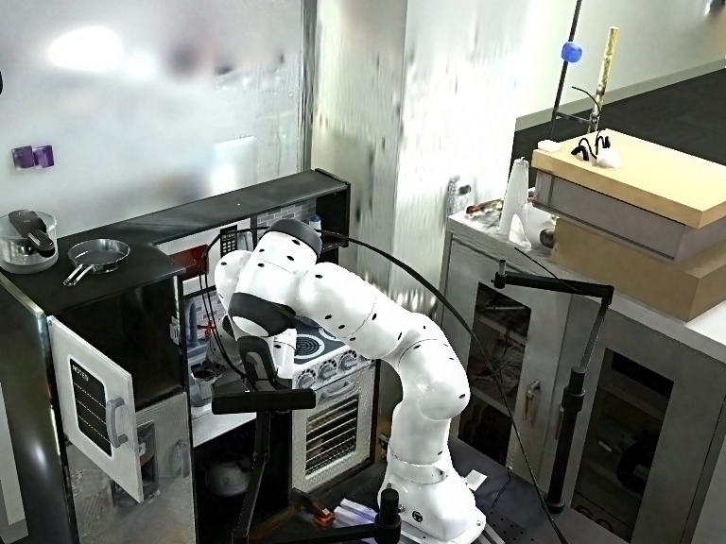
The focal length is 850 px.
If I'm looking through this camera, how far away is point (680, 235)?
6.4 ft.

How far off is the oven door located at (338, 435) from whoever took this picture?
7.7 ft.

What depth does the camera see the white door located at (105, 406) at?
5.0 ft.

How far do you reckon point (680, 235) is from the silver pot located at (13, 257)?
4.7 ft.

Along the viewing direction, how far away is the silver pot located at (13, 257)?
5.5 ft.

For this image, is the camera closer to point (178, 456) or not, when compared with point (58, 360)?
Nope.

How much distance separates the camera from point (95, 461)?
5.3 ft.

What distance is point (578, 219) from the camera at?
7.0 ft.

